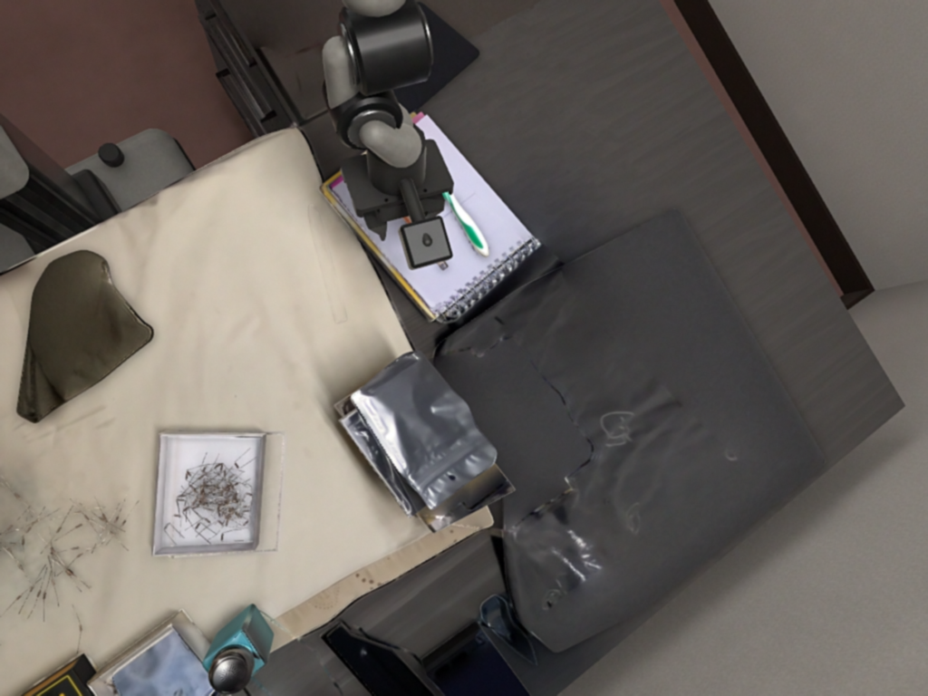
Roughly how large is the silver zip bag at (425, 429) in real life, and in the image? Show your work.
True span ≈ 14.8 cm
Edges: (381, 370), (466, 484)
Span in the image = √((466 − 381)² + (484 − 370)²) = 142 px
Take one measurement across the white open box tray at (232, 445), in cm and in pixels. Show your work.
True span ≈ 13.2 cm
Edges: (205, 552), (212, 432)
Span in the image = √((212 − 205)² + (552 − 432)²) = 120 px
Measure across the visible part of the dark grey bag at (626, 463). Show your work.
True span ≈ 42.8 cm
Edges: (523, 286), (690, 571)
Span in the image = √((690 − 523)² + (571 − 286)²) = 330 px
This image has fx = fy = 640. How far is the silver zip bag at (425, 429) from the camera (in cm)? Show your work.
Depth = focal length × true span ÷ span in the image = 640 × 14.8 ÷ 142 = 66.7 cm
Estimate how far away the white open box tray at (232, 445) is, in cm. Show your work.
Depth = focal length × true span ÷ span in the image = 640 × 13.2 ÷ 120 = 70.4 cm
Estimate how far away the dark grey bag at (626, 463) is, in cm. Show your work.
Depth = focal length × true span ÷ span in the image = 640 × 42.8 ÷ 330 = 83.0 cm
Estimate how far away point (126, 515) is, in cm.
71.2
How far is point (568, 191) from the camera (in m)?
0.861
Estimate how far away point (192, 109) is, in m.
1.488
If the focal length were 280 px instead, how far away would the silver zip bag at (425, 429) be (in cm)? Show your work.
Depth = focal length × true span ÷ span in the image = 280 × 14.8 ÷ 142 = 29.2 cm
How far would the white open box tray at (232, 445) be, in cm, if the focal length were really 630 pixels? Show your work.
Depth = focal length × true span ÷ span in the image = 630 × 13.2 ÷ 120 = 69.3 cm
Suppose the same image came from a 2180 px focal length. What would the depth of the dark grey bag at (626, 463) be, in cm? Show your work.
Depth = focal length × true span ÷ span in the image = 2180 × 42.8 ÷ 330 = 282.7 cm
